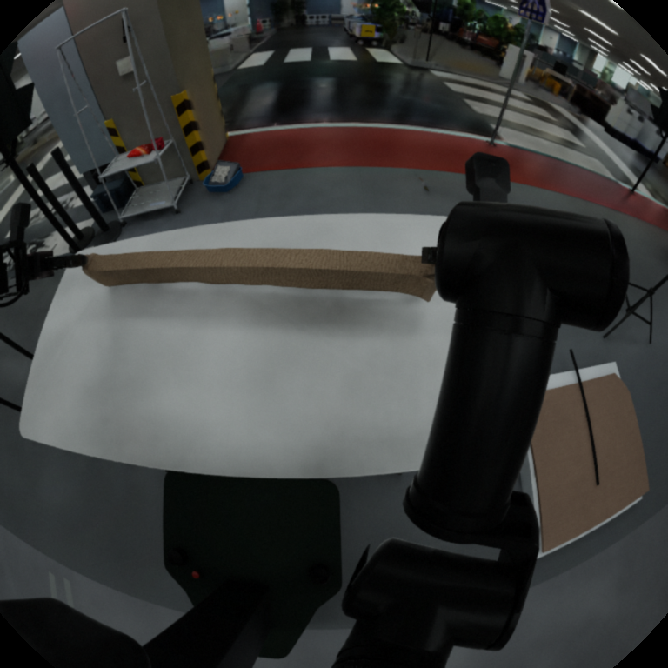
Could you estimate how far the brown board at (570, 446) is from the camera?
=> It's roughly 105.0 cm from the lens.
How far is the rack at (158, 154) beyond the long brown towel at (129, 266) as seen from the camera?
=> About 95.6 cm further away.
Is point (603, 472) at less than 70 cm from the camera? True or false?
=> false
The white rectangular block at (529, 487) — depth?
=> Around 102.4 cm.
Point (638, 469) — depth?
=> About 93.5 cm.
